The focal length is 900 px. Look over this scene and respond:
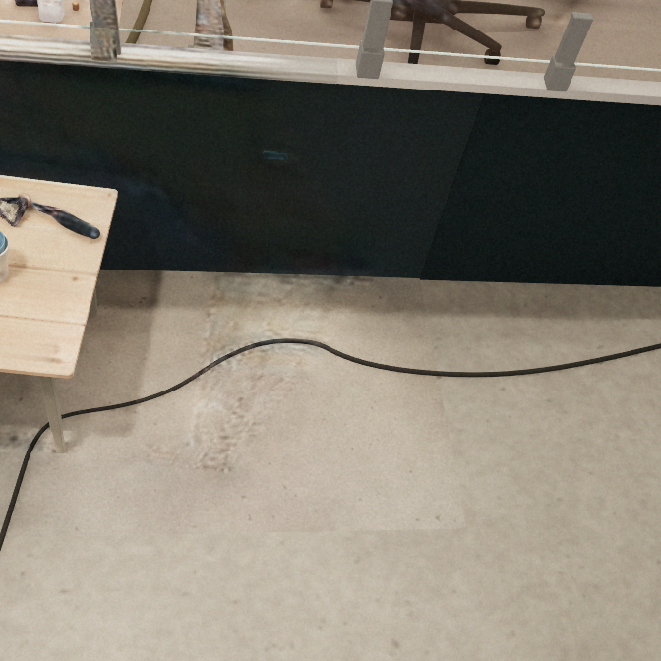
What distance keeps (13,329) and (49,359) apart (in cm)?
12.2

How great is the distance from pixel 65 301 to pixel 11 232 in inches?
10.20

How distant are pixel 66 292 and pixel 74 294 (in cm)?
1.9

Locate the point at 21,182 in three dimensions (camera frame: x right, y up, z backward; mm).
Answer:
(-805, 385, -2336)

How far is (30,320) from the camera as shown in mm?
2085

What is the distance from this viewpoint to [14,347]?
203.4 centimetres

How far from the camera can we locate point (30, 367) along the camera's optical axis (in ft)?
6.594

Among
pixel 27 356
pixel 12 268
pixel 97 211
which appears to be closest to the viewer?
pixel 27 356

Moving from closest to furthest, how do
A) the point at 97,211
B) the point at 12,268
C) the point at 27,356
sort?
the point at 27,356, the point at 12,268, the point at 97,211

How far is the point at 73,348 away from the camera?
205.6cm

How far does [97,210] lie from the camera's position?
231.7 centimetres

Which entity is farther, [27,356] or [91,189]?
[91,189]

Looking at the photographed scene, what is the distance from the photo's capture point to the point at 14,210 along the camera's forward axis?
87.60 inches

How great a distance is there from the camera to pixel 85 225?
2.234 metres

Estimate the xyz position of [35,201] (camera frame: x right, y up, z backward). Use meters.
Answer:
(-0.757, 0.332, -2.305)

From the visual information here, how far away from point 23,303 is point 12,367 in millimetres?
181

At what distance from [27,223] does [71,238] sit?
119 millimetres

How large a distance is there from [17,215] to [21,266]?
0.464ft

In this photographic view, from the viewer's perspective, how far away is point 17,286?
2.136 m

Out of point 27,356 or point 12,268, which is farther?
point 12,268

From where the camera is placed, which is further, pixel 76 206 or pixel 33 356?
pixel 76 206

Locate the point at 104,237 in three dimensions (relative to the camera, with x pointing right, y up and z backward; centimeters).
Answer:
(-57.1, 23.5, -226.7)

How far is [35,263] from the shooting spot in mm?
2187
